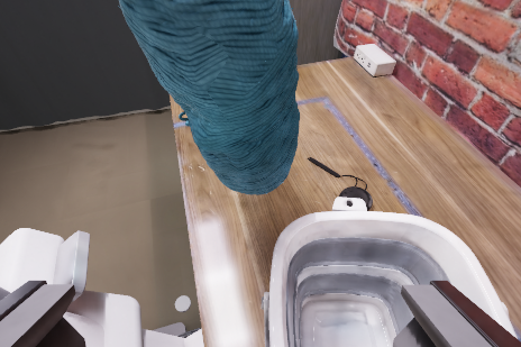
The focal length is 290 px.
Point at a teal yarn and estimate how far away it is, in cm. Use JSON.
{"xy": [234, 17], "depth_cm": 15.5}
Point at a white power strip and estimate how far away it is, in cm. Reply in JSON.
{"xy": [383, 64], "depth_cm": 93.5}
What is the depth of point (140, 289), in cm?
141.0
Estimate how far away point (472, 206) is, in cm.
62.5
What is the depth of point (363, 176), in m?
0.686
